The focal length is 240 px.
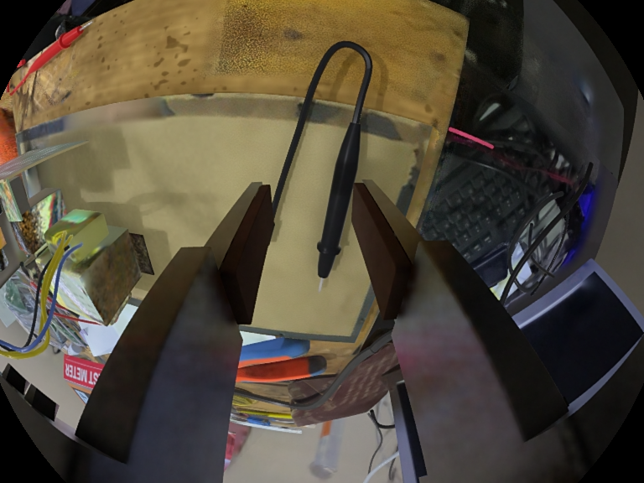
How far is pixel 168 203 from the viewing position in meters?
0.128

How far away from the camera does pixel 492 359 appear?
1.9cm

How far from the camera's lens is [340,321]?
18.5 centimetres

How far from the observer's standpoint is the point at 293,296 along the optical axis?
0.555 ft

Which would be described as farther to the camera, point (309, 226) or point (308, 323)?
point (308, 323)

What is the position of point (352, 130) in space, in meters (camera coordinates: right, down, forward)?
(0.014, -0.051, 0.102)

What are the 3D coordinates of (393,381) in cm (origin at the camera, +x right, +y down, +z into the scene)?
(11.3, 22.2, 32.7)

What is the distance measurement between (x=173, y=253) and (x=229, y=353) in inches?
5.52

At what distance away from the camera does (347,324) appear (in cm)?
18.8

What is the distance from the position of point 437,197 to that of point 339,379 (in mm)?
232

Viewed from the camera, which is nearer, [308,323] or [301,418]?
[308,323]

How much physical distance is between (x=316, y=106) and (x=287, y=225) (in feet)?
0.223

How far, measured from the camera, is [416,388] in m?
0.035

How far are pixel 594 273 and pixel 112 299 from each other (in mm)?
590

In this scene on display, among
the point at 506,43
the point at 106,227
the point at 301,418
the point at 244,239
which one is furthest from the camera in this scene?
the point at 301,418

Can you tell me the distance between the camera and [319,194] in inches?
5.05

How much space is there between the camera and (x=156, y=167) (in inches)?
4.54
